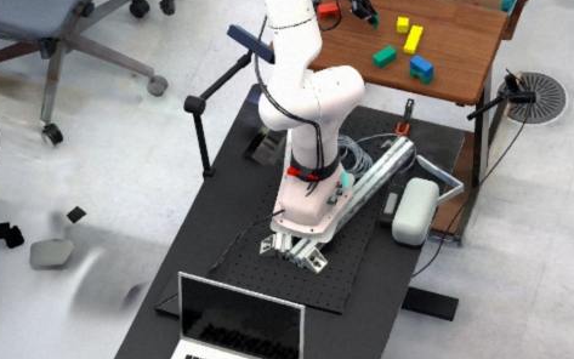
> What depth would a depth sensor at the camera report for pixel (359, 198) in feet? Digits only.
12.3
> What is the depth value of the rounded off-white case at (409, 210) in feet? Digits only.
12.1
> Compare the depth of pixel (287, 351) and pixel (503, 23); which is closer to the camera?
pixel (287, 351)
> Where along the depth axis is pixel (481, 34), counting from the camera in feet? Digits only.
13.4
> Find the distance between pixel (322, 295) and the camera. Give it in feet. Digits only.
11.9
> Pixel (450, 159) is how far from the camera in feet? Digits only.
12.7
> How far off is pixel (202, 237) from whoever took this picture in feet? Digits only.
12.4
